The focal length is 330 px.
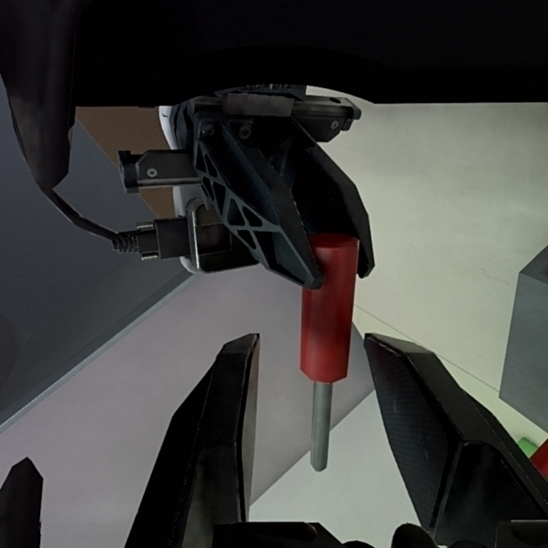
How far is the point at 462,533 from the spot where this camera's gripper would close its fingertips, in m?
0.060

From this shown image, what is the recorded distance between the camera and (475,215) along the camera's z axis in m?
0.222

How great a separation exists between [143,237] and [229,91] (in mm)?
93

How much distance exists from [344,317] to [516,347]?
149mm

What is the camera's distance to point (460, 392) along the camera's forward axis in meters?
0.067

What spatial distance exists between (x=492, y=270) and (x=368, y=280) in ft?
0.707

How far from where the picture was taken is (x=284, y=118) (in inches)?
5.62

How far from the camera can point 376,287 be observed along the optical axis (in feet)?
1.478

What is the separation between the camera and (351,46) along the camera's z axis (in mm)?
15

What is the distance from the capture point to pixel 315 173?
0.123 meters

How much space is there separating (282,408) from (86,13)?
82.1cm

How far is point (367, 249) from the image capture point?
0.357 ft

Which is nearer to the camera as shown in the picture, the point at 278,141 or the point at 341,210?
the point at 341,210

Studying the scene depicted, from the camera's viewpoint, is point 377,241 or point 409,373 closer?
point 409,373

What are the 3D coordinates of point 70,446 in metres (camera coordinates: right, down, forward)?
(-0.361, 0.305, 0.588)

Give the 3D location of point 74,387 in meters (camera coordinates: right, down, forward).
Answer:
(-0.337, 0.192, 0.561)

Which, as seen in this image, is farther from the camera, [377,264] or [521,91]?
[377,264]

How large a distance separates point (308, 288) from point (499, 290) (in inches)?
8.68

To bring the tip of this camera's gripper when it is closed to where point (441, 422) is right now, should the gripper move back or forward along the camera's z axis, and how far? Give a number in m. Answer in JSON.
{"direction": "back", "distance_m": 0.050}

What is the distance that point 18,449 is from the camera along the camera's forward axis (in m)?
0.553

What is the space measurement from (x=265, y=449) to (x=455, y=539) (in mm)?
807

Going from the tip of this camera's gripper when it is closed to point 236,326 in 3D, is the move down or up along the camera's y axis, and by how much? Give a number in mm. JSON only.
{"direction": "down", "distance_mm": 82}

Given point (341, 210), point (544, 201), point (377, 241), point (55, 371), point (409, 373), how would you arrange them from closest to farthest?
point (409, 373), point (341, 210), point (544, 201), point (377, 241), point (55, 371)

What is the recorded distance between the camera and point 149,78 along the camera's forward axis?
1.5cm

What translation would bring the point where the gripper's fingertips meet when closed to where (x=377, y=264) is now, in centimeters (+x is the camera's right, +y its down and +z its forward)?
(11.2, -3.3, 28.6)

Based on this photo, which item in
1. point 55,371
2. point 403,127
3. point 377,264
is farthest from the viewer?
point 55,371

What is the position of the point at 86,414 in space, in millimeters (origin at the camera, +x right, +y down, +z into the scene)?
(-329, 246, 583)
